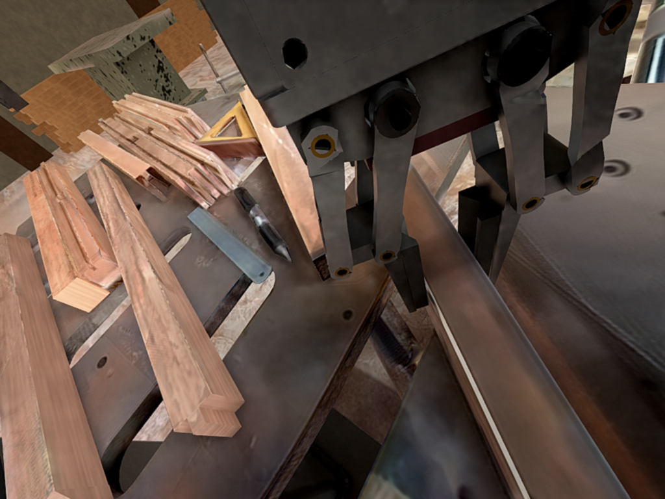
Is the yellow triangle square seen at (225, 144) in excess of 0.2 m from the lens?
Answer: yes
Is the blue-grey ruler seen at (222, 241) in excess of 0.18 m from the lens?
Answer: yes
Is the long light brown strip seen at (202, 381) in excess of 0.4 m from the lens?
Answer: no
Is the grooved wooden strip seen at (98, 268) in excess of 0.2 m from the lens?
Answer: yes
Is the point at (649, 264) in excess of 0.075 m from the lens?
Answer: yes
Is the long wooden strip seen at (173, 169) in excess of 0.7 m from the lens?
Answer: no
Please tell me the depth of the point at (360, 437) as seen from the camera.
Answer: 0.809 m
